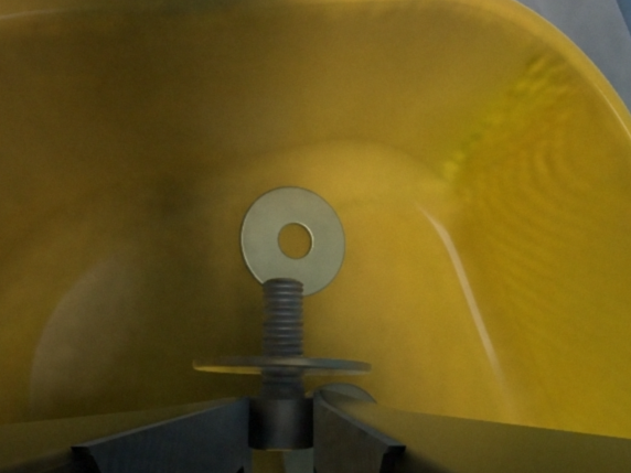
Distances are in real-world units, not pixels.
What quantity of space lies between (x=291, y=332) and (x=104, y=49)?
54 mm

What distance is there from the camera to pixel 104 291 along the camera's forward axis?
0.10m

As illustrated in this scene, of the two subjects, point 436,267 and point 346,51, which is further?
point 436,267

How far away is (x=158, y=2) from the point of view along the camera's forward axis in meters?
0.06

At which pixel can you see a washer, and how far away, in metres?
(312, 366), 0.062 metres

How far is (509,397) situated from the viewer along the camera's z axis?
13.9 centimetres

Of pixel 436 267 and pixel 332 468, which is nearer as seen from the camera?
pixel 332 468

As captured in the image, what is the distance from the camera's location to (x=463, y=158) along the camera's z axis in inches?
5.00

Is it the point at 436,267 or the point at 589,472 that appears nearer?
the point at 589,472

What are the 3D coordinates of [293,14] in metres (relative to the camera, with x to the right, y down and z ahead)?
(-0.004, -0.038, 0.073)

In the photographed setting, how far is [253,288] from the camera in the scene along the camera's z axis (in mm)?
114

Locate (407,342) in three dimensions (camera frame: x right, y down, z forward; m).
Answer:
(0.028, 0.033, 0.130)

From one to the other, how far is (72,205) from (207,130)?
1.38 inches

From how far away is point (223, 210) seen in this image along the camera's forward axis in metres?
0.12

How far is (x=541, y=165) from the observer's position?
116 millimetres

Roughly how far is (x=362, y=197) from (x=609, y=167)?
6.4 centimetres

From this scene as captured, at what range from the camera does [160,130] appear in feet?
0.28

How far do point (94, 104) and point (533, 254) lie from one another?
4.69 inches
